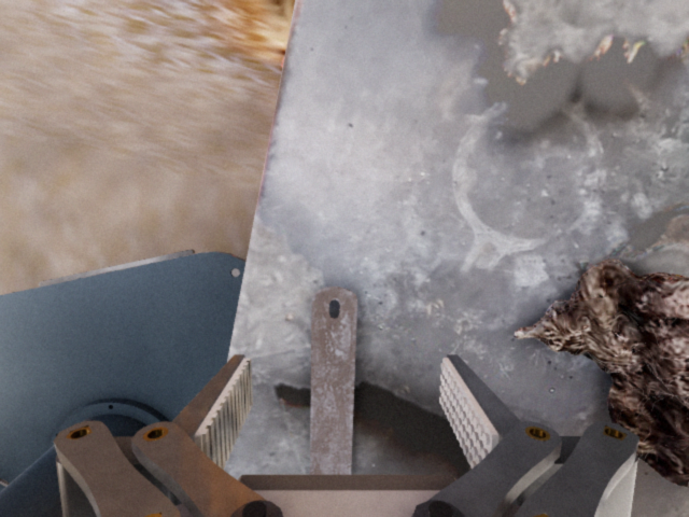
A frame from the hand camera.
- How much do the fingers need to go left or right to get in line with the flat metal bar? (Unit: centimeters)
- Around 1.0 cm to the left.
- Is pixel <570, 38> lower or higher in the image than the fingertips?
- Pixel <570, 38> is higher in the image.
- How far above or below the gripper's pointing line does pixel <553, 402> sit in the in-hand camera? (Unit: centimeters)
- About 3.9 cm down.
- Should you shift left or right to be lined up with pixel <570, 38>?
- It's right for pixel <570, 38>.
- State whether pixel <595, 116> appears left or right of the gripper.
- Should be right.
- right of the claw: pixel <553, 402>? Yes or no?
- Yes.
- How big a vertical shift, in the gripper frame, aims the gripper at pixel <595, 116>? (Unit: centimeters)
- Just 12.0 cm up.
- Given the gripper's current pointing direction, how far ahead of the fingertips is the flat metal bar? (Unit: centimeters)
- Approx. 3.0 cm.
